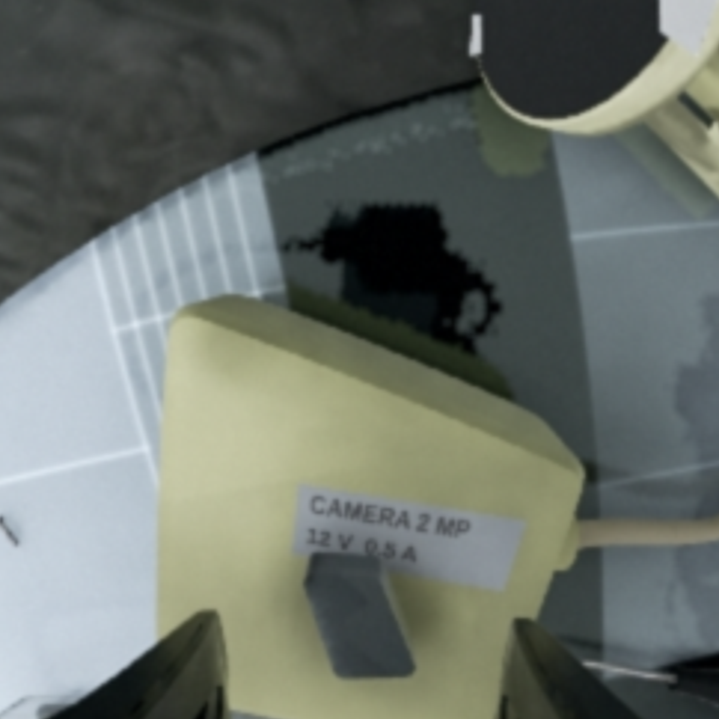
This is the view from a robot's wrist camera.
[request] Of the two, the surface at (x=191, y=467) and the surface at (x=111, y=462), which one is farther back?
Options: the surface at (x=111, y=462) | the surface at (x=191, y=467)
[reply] the surface at (x=111, y=462)
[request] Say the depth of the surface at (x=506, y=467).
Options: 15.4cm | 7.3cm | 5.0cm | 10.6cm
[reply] 10.6cm
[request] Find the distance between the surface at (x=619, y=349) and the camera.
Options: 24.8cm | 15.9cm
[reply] 15.9cm
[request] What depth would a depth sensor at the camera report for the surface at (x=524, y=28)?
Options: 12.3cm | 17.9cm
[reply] 12.3cm
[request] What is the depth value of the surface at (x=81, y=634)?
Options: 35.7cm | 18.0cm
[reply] 18.0cm
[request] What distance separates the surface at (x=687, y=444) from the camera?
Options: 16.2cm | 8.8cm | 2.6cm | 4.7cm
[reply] 16.2cm
